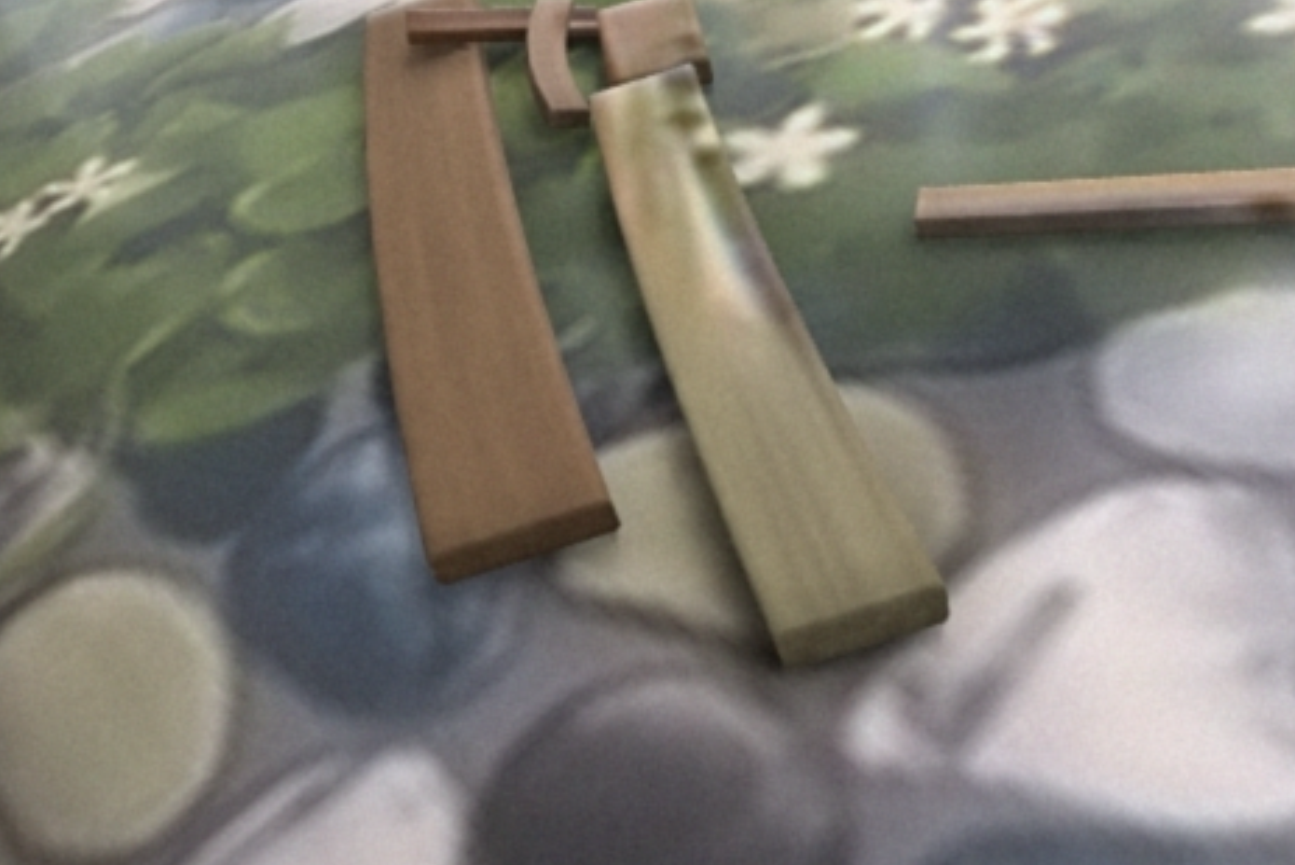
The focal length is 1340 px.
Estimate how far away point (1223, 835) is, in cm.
12.7
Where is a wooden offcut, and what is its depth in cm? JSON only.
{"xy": [843, 555], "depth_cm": 15.1}
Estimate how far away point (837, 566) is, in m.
0.15
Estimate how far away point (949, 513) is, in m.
0.16
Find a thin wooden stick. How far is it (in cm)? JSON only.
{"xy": [1279, 188], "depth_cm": 18.3}
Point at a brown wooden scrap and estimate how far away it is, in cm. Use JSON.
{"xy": [496, 398], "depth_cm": 18.7}
